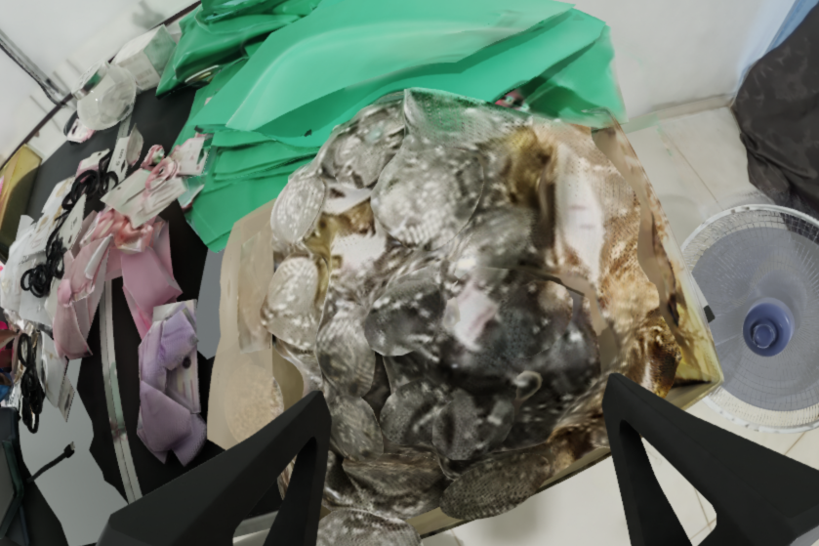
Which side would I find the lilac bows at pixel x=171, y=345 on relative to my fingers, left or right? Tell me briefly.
Left!
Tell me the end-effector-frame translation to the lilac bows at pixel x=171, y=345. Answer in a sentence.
The gripper should go 19.2 cm left, 4.5 cm down and 8.1 cm forward.
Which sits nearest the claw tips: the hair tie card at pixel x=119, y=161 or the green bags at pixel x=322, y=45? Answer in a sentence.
It would be the green bags.
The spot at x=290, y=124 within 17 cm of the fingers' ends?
no
